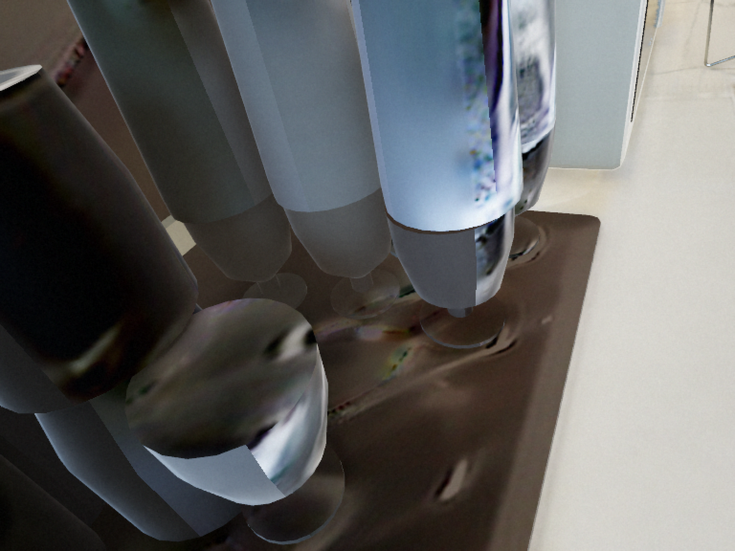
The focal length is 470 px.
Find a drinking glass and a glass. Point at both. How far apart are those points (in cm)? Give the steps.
Drinking glass: at (478, 267), depth ≈ 22.2 cm
Glass: at (204, 388), depth ≈ 15.0 cm
Gap in the image plane ≈ 11.2 cm
Depth gap = 22.2 − 15.0 = 7.2 cm
Distance = √(gap in the image plane² + depth gap²) = √(11.2² + 7.2²) = 13.3 cm
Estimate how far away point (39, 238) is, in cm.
12.8
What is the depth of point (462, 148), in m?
0.19
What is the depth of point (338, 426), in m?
0.24
